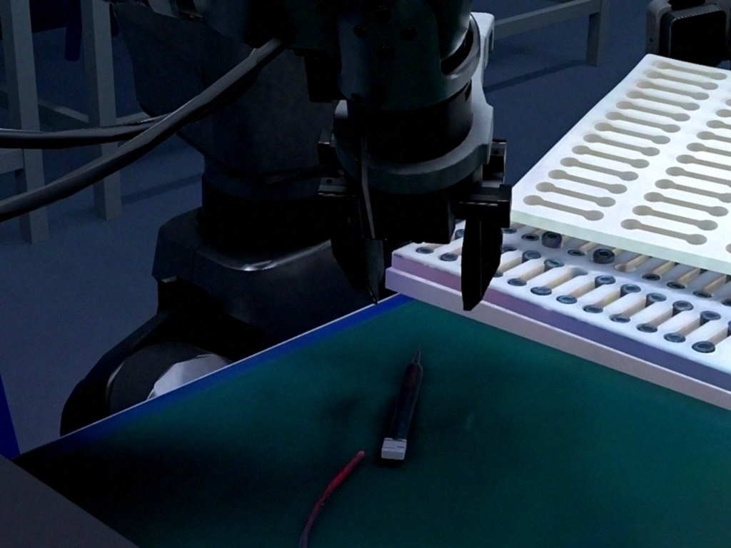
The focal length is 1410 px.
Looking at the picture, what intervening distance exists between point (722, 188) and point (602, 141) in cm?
8.7

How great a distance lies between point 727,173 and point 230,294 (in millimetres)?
304

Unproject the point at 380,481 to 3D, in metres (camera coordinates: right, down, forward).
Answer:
(0.006, 0.089, 0.602)

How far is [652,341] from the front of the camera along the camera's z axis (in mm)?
688

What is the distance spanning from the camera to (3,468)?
0.232 metres

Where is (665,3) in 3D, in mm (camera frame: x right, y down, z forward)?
(200, -180, 941)

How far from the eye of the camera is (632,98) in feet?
2.899

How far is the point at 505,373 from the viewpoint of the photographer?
694mm

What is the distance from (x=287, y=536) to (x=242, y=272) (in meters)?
0.316

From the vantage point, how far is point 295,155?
82.6 cm

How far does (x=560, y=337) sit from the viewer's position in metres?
0.715

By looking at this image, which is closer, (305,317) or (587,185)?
(587,185)

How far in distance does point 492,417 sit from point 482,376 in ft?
0.131

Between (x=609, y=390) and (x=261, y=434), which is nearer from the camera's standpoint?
(x=261, y=434)

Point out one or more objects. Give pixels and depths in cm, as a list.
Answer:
- foam tray [591, 349]: 70.5 cm

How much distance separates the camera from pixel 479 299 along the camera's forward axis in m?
0.622

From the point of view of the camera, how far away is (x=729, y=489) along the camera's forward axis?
59.9 centimetres

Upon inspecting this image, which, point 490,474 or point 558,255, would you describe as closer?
point 490,474
